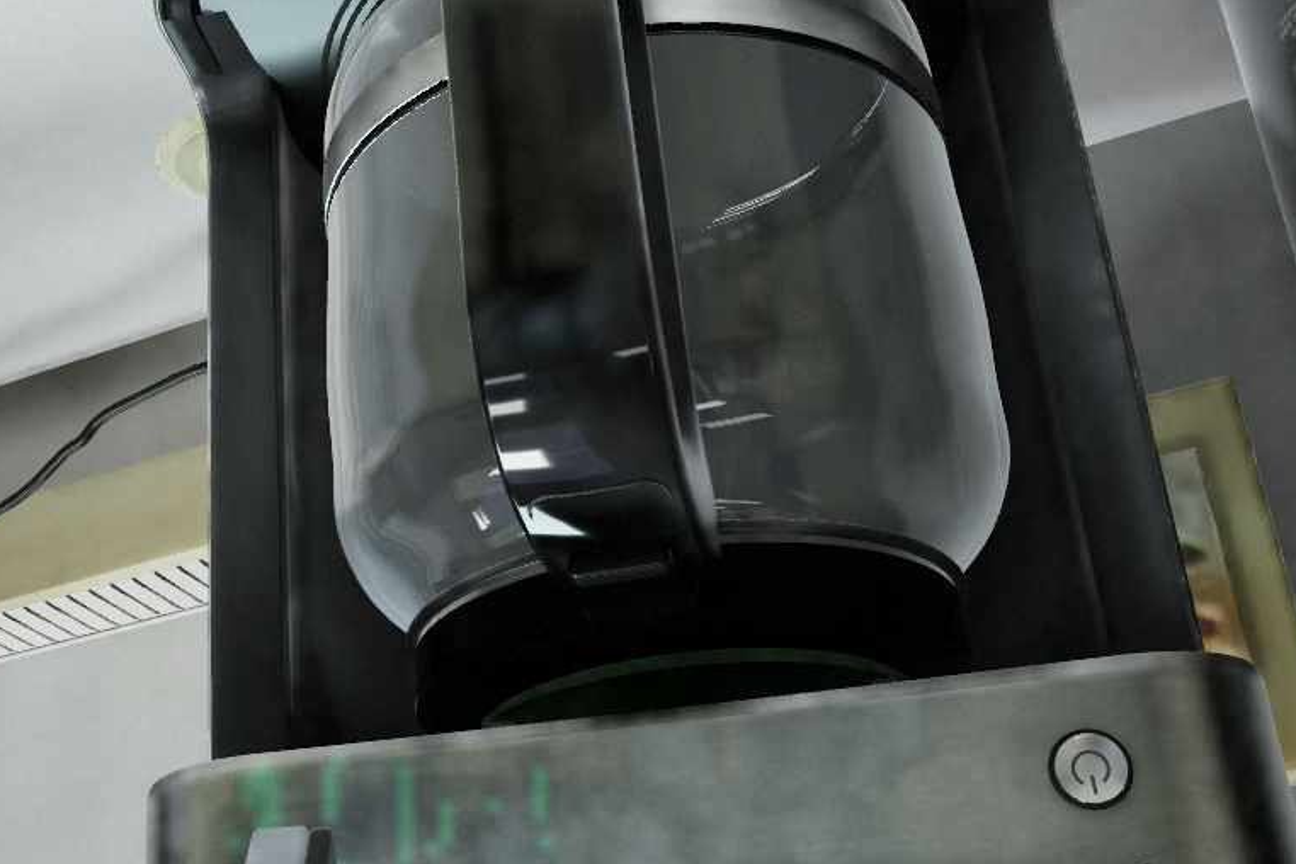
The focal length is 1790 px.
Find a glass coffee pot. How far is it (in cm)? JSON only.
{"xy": [713, 269], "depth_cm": 33.9}
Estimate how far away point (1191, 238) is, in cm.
60.2
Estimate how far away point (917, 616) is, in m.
0.342
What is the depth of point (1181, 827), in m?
0.279
